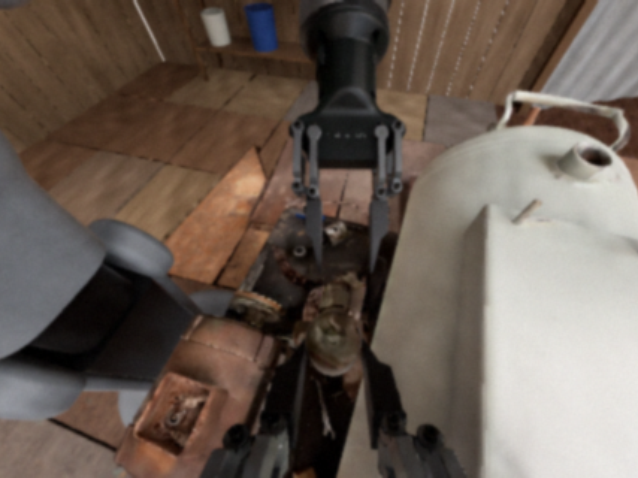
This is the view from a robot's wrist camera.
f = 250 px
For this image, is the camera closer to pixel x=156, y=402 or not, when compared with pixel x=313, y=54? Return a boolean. False
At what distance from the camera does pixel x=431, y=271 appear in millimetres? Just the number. 252
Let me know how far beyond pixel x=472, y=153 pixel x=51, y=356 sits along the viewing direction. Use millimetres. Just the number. 76
